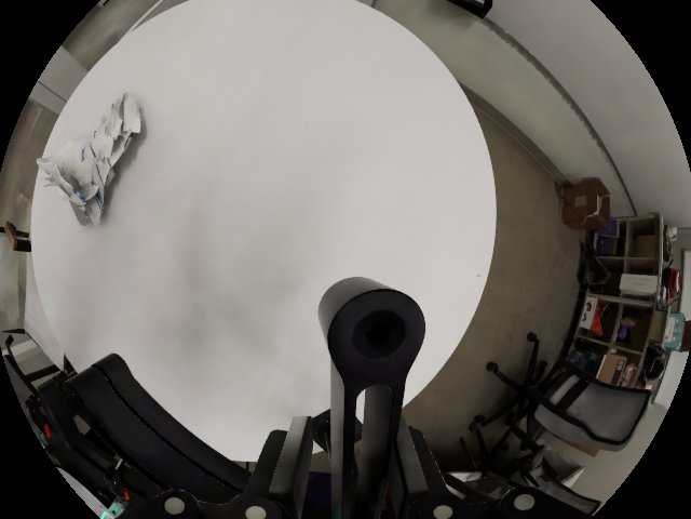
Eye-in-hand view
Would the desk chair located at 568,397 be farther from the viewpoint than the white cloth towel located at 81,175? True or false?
true

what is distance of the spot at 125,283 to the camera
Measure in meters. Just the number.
0.247

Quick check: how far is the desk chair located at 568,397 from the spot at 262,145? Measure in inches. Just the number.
62.7

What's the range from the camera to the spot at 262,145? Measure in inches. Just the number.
11.0

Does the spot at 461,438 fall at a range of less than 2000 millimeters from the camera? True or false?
true

